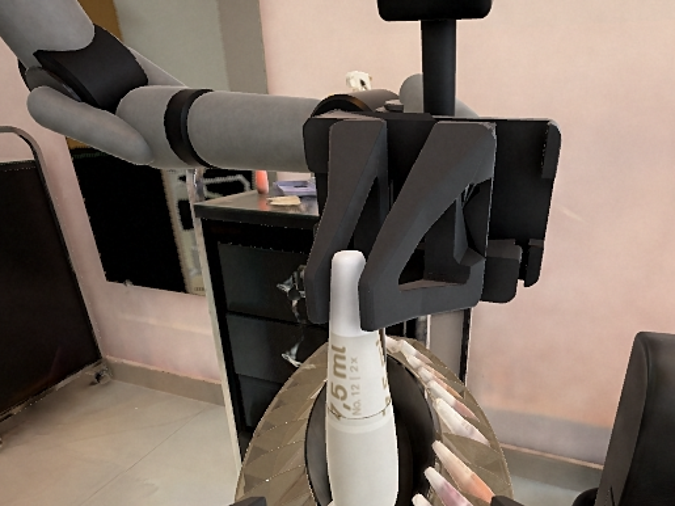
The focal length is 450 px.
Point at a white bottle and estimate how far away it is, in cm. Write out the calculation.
Position in the image: (362, 445)
Edges: (327, 465), (398, 459)
Apparent span = sqrt((398 - 327)^2 + (465 - 459)^2) = 71 px
True span: about 2.2 cm
Depth = focal length * true span / apparent span = 450 * 2.2 / 71 = 13.9 cm
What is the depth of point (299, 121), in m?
0.316
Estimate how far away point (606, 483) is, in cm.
87.6
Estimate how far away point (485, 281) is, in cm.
17.8
